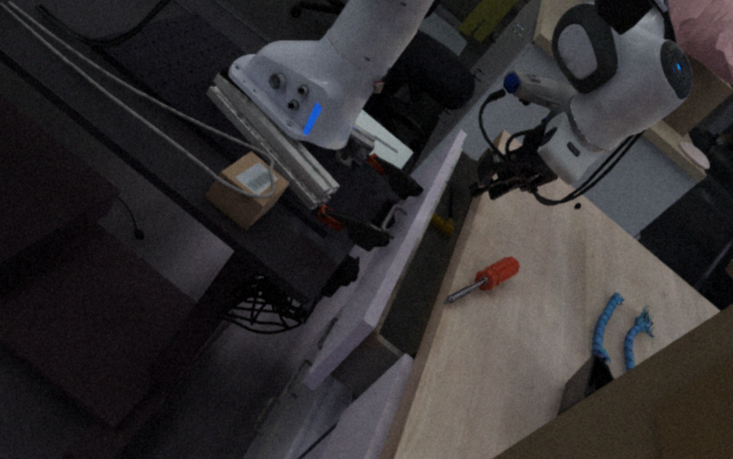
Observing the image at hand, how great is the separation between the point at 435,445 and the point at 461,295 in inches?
9.87

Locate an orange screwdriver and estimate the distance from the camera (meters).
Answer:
(491, 280), 0.950 meters

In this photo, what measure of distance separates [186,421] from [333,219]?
0.763 m

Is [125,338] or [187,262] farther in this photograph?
[187,262]

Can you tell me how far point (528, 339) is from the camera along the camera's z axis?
949 millimetres

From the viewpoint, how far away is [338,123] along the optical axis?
3.604ft

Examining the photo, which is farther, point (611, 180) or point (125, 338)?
point (611, 180)

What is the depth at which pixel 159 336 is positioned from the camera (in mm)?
1532

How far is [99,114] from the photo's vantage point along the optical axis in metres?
0.953

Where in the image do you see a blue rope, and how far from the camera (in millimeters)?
(628, 351), 1090 millimeters

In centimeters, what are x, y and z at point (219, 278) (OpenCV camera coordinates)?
(-27.3, 9.1, 129.6)

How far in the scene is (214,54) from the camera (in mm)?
1233

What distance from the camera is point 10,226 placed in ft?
4.548

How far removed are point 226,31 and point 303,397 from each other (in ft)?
2.321

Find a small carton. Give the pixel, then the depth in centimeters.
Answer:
(251, 212), 94.9 centimeters

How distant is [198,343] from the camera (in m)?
1.379

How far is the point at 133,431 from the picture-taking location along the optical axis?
4.472ft

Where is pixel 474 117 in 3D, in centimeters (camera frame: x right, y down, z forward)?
(41.7, -43.5, 269.6)

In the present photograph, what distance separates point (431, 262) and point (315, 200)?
294mm

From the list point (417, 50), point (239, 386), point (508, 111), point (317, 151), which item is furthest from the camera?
point (417, 50)
